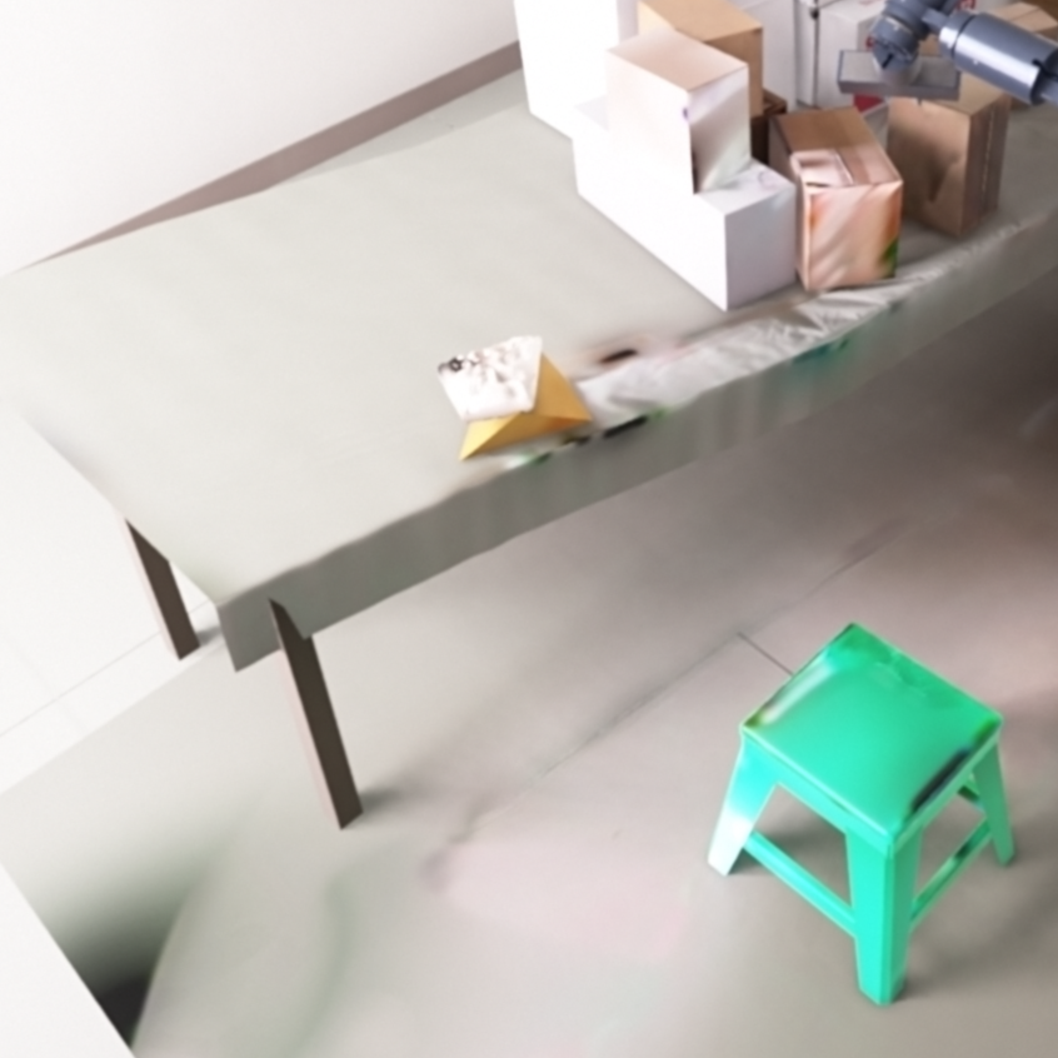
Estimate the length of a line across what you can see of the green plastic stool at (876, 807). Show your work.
Physical span ≈ 32.6 cm
Edge pixels: (758, 708), (958, 876)
Apparent span = sqrt((958 - 758)^2 + (876 - 708)^2) = 261 px
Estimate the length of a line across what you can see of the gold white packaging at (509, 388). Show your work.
Physical span ≈ 12.7 cm
Edge pixels: (496, 345), (525, 440)
Apparent span = sqrt((525 - 496)^2 + (440 - 345)^2) = 99 px
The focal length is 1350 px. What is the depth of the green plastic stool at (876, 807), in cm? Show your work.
Distance = focal length * physical span / apparent span = 1350 * 32.6 / 261 = 168.6 cm
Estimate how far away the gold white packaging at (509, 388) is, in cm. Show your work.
Distance = focal length * physical span / apparent span = 1350 * 12.7 / 99 = 173.2 cm
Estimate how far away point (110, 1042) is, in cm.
167.1
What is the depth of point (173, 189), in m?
3.177
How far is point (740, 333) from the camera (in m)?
1.900
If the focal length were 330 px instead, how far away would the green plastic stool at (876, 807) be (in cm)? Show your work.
Distance = focal length * physical span / apparent span = 330 * 32.6 / 261 = 41.2 cm
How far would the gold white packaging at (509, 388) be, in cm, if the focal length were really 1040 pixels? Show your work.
Distance = focal length * physical span / apparent span = 1040 * 12.7 / 99 = 133.4 cm
